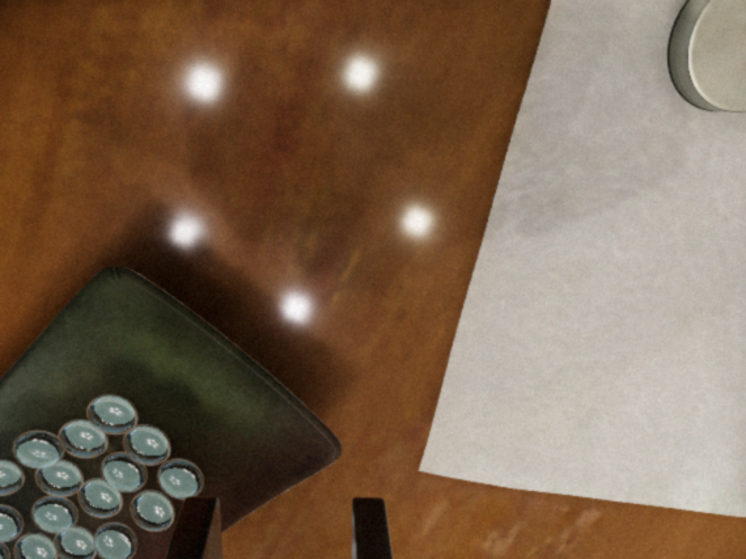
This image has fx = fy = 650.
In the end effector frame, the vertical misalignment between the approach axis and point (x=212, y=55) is 9.9 cm up.
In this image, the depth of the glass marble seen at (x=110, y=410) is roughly 22.9 cm.
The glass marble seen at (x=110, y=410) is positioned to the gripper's left.
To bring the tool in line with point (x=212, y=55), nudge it left.
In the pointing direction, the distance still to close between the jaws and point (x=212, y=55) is 10.2 cm.
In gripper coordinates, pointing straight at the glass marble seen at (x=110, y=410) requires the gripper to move down.
